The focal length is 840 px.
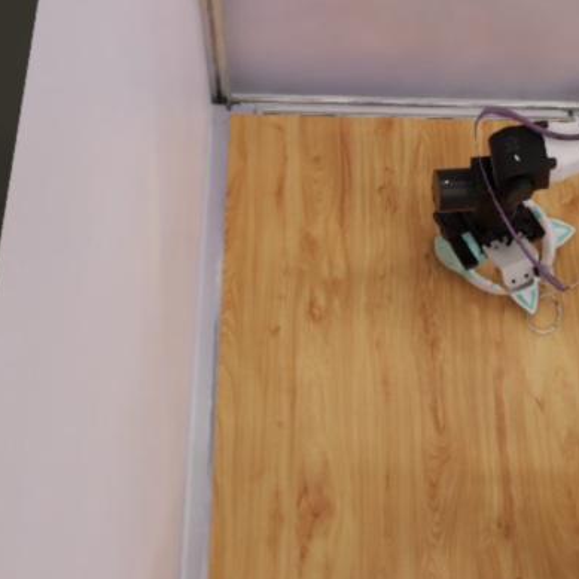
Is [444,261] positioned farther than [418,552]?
Yes

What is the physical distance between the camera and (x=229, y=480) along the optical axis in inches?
49.92

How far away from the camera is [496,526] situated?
1.253m

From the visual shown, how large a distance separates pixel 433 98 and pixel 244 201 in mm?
418

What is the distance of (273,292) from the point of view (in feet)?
4.493

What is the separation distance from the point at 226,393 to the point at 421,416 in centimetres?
30.4

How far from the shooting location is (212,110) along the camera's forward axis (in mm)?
1496

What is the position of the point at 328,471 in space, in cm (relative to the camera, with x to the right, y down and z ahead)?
(5.8, 27.3, 127.5)

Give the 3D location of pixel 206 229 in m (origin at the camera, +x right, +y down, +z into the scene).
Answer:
(-0.141, -0.101, 1.417)

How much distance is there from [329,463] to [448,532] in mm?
199

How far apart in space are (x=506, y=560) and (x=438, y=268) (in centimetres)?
45.9

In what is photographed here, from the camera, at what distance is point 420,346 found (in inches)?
52.90

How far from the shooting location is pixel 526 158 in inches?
39.93

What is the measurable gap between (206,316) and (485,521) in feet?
1.745

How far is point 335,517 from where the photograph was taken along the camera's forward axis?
1253 millimetres

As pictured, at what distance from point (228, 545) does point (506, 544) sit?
40.7cm

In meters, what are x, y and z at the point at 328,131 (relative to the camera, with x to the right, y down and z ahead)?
(0.068, -0.279, 1.473)

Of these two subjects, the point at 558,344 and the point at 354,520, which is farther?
the point at 558,344

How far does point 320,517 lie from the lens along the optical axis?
1.252 metres

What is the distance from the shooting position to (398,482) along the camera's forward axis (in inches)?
50.05

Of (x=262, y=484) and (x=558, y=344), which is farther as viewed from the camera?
(x=558, y=344)
